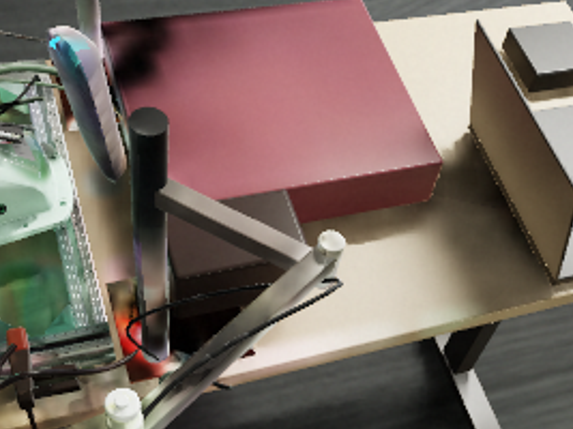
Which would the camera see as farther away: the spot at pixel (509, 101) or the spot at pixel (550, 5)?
The spot at pixel (550, 5).
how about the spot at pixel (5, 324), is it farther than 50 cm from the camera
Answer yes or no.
Yes.
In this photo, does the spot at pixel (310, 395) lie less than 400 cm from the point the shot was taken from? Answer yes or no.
Yes.
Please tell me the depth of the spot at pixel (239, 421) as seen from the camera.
203.8 cm.
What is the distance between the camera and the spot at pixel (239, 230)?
78.6 cm.
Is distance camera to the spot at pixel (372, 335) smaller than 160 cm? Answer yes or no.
Yes.
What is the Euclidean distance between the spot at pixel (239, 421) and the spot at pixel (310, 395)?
19.3 cm.
